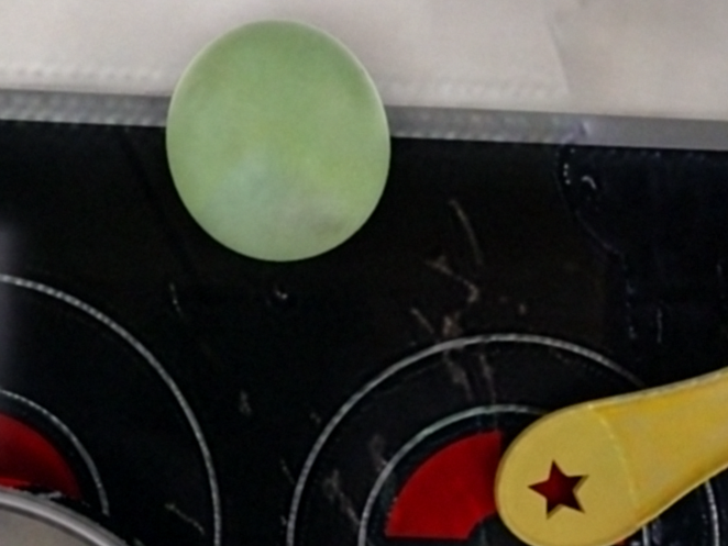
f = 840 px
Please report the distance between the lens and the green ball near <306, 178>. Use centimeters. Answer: 13.7 centimeters
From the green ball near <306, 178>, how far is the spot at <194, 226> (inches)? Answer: 1.7 inches
